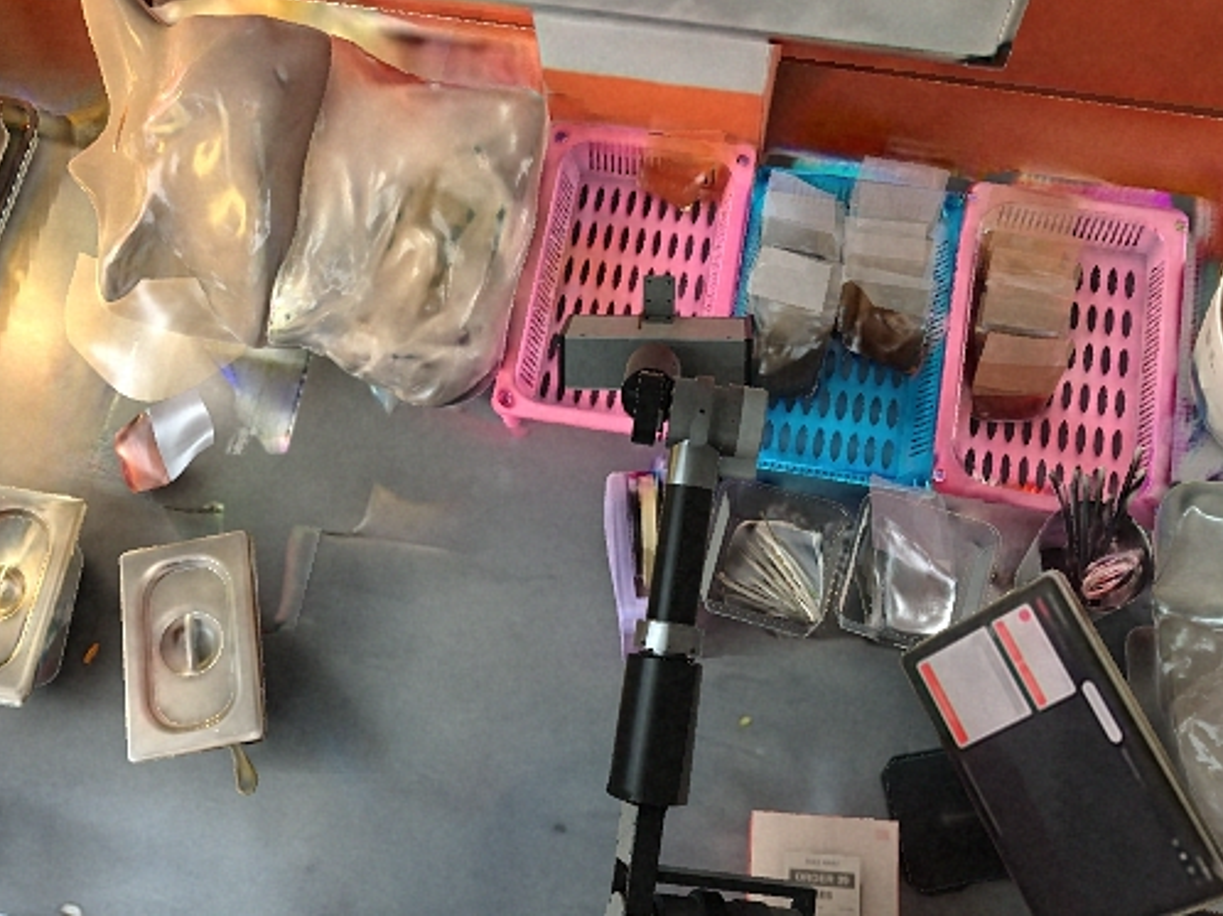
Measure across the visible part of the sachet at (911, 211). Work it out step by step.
True span ≈ 7.5 cm
Opposite edges: (860, 203), (940, 216)
Apparent span = √((940 - 860)² + (216 - 203)²) = 81 px
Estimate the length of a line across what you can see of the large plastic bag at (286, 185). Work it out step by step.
True span ≈ 44.3 cm
Opposite edges: (71, 175), (537, 198)
Apparent span = √((537 - 71)² + (198 - 175)²) = 467 px
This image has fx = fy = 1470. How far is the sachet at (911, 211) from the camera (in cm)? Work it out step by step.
Depth = focal length × true span / apparent span = 1470 × 7.5 / 81 = 136.1 cm
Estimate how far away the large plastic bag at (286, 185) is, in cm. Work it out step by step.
Depth = focal length × true span / apparent span = 1470 × 44.3 / 467 = 139.4 cm
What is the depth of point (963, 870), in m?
1.209
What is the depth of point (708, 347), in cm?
114.8
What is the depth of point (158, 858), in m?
1.265
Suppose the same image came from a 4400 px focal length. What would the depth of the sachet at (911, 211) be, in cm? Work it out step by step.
Depth = focal length × true span / apparent span = 4400 × 7.5 / 81 = 407.4 cm
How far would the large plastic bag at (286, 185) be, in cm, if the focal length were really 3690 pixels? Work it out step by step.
Depth = focal length × true span / apparent span = 3690 × 44.3 / 467 = 350.0 cm
